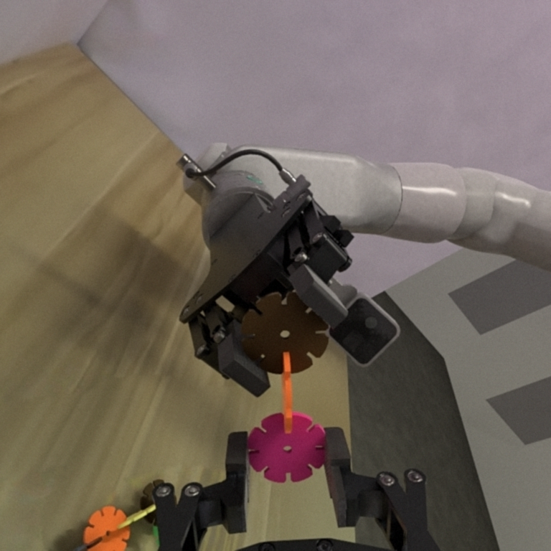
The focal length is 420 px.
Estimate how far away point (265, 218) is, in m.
0.22
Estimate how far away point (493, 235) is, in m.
0.48
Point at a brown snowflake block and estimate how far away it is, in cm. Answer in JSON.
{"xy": [265, 326], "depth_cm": 15.2}
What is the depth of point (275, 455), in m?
0.17
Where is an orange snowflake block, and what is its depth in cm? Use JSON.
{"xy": [287, 415], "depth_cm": 14.6}
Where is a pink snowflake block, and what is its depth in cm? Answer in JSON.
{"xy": [274, 445], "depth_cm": 16.6}
